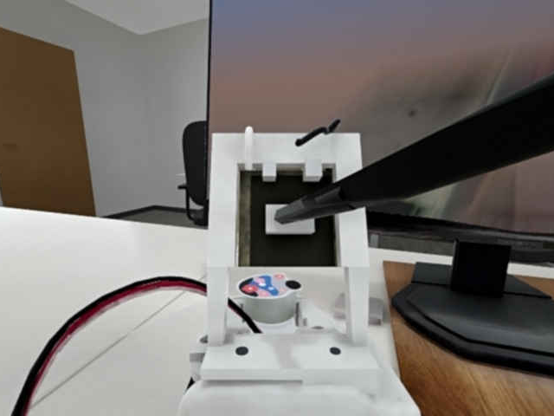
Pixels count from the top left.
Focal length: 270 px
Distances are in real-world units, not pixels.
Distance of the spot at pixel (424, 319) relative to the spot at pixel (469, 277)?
10.0 centimetres

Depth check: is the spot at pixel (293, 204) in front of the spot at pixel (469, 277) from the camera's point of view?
yes

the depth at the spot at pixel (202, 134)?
162.1 centimetres

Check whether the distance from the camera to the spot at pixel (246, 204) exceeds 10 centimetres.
no

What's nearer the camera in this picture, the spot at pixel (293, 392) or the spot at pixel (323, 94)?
the spot at pixel (293, 392)

